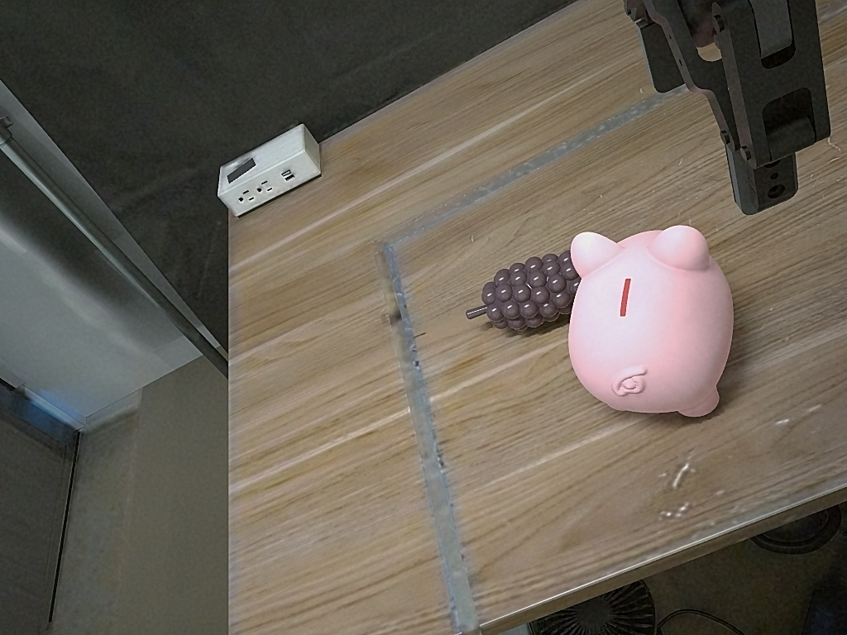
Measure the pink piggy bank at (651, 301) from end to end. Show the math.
Actual size ≈ 13.8 cm
Edge pixels: (648, 412), (653, 230)
Size in pixels = sqrt((653 - 648)^2 + (412 - 230)^2) = 182 px
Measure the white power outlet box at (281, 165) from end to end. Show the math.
Actual size ≈ 15.4 cm
Edge pixels: (220, 198), (319, 146)
Size in pixels = sqrt((319 - 220)^2 + (198 - 146)^2) = 112 px
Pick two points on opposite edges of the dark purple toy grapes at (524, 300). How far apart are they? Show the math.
Actual size ≈ 6.0 cm
Edge pixels: (512, 265), (534, 327)
Size in pixels = sqrt((534 - 512)^2 + (327 - 265)^2) = 66 px
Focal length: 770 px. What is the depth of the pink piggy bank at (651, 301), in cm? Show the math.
Depth = focal length * actual size / size in pixels = 770 * 13.8 / 182 = 58.4 cm
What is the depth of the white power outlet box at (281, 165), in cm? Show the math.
Depth = focal length * actual size / size in pixels = 770 * 15.4 / 112 = 105.9 cm
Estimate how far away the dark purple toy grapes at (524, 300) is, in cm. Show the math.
Depth = focal length * actual size / size in pixels = 770 * 6.0 / 66 = 70.0 cm
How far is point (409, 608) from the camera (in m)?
0.61
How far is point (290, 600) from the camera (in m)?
0.66
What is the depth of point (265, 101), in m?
1.05
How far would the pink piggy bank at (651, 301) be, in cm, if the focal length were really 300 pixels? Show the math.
Depth = focal length * actual size / size in pixels = 300 * 13.8 / 182 = 22.7 cm
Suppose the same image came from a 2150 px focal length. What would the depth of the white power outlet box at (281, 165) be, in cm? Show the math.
Depth = focal length * actual size / size in pixels = 2150 * 15.4 / 112 = 295.6 cm
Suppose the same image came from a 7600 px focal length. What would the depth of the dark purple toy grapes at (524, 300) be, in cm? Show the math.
Depth = focal length * actual size / size in pixels = 7600 * 6.0 / 66 = 690.9 cm
